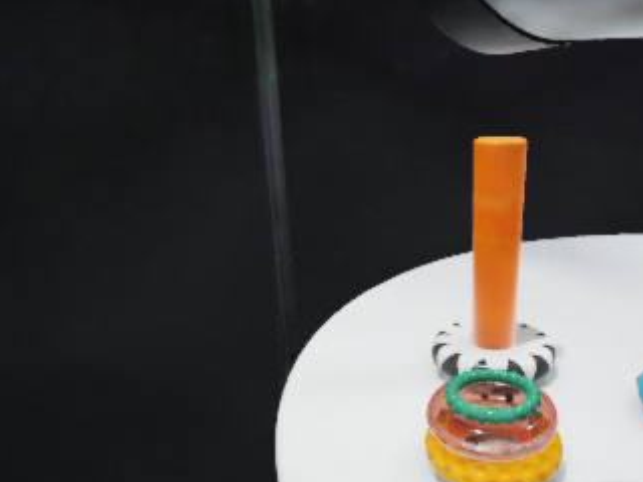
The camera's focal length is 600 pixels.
Q1. Which of the ring stacking stand at pixel [497, 340] and pixel [135, 400] is at the front, depth-wise?
A1. ring stacking stand at pixel [497, 340]

Q2. I want to know how far pixel [270, 356] is from the camera. (in cm) Number only.
A2. 166.0

Q3. How far away from the viewer does the small green ring at pixel [451, 394] sit in cm? Number only.
A3. 35.4

Q4. Check if the yellow-orange ring at pixel [449, 460] is closer to camera than pixel [491, 157].
A4. Yep

